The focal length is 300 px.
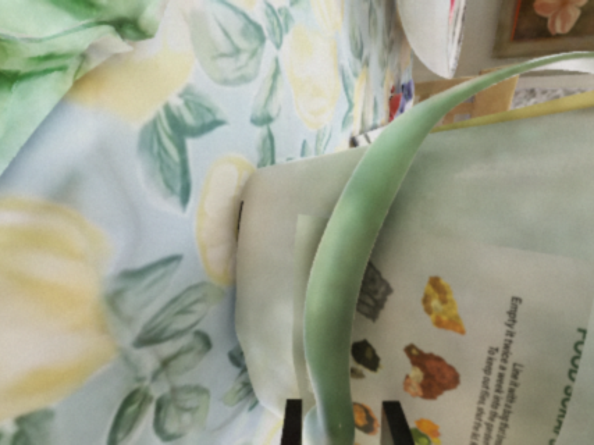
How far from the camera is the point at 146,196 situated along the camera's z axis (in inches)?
5.09

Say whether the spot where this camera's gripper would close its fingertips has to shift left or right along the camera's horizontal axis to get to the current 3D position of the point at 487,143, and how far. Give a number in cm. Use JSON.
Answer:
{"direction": "right", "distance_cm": 5.8}

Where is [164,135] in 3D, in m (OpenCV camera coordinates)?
(-0.057, -0.038, 0.133)

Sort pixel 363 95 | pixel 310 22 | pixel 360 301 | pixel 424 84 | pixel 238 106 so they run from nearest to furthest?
pixel 360 301 < pixel 238 106 < pixel 310 22 < pixel 363 95 < pixel 424 84

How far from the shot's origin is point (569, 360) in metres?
0.09

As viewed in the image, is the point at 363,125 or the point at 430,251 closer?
the point at 430,251

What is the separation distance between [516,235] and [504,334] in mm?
36

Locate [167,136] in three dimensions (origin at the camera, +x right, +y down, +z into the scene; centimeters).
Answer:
(-5.6, -3.7, 13.4)

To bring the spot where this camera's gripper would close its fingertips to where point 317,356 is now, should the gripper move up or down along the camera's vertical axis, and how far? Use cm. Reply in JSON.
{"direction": "up", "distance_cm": 3.0}

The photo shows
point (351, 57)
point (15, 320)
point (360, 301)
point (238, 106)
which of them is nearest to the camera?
point (15, 320)

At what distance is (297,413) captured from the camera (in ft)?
0.38

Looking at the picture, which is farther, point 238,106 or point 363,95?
point 363,95

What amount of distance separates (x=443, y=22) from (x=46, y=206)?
1.298 ft

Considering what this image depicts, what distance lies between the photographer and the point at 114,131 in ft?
0.38

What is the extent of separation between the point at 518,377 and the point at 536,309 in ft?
0.09

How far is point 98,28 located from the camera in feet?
0.29

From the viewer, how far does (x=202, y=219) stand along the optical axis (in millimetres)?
158

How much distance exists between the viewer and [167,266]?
143mm

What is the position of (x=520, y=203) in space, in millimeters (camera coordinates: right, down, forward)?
(81, -7, 102)

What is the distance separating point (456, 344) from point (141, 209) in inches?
5.43

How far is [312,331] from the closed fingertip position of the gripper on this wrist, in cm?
4.0

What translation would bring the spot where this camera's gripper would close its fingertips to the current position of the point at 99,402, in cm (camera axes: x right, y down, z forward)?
(-9.7, -1.2, 0.0)

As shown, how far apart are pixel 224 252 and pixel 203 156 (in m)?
0.06

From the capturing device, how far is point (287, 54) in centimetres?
20.1

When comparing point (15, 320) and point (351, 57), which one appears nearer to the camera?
point (15, 320)

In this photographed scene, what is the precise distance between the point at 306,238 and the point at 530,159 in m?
0.10

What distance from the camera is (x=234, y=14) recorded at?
15.7cm
